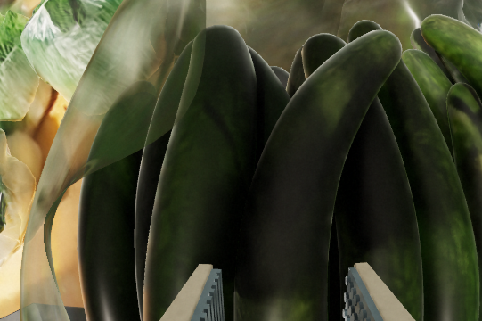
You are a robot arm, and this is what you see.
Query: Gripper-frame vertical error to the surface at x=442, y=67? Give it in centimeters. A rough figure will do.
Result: 10 cm up.
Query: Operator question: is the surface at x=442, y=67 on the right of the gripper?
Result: Yes.
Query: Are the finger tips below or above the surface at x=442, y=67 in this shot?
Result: Below.
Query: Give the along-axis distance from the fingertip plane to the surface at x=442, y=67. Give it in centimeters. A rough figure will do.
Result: 16 cm.
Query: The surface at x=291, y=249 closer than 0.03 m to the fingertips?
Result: Yes.
